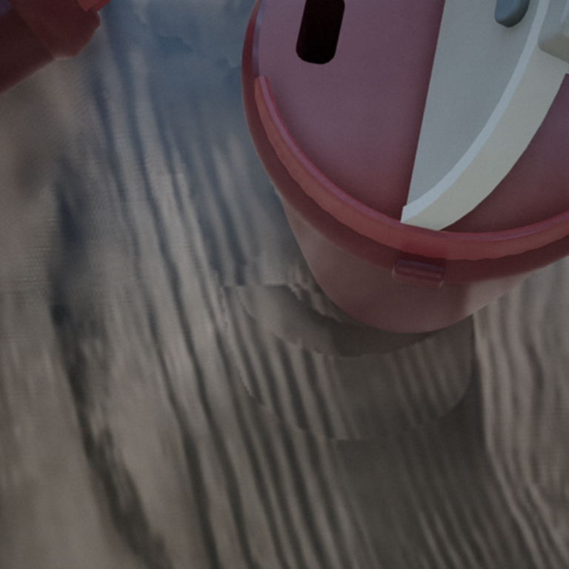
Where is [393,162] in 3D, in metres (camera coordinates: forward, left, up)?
(0.257, -0.021, 0.024)

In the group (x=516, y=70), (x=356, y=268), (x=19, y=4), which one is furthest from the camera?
(x=19, y=4)

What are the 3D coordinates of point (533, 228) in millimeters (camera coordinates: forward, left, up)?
(246, -46, 10)

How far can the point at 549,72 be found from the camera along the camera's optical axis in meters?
0.224

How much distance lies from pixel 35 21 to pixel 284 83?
0.354 ft

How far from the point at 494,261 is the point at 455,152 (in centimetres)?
3.0

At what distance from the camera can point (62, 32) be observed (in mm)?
351

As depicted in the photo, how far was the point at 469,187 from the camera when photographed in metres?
0.234

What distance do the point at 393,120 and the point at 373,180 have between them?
0.043 ft

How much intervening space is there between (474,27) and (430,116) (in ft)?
0.060

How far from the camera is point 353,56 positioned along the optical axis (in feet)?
0.862

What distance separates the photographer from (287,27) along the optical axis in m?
0.264

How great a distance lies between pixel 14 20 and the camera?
1.119ft

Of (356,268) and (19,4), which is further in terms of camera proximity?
(19,4)

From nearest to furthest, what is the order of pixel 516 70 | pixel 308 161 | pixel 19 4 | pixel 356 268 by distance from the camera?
pixel 516 70 → pixel 308 161 → pixel 356 268 → pixel 19 4

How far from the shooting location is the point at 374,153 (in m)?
0.258

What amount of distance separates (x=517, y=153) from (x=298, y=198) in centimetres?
5.0

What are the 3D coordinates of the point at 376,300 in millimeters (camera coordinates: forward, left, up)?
(317, -22, -4)

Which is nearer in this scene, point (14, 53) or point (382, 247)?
point (382, 247)

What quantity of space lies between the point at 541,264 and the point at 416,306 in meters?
0.054

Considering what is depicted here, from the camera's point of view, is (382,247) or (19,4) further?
(19,4)

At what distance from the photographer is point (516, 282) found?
303 mm

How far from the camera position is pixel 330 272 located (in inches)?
12.41
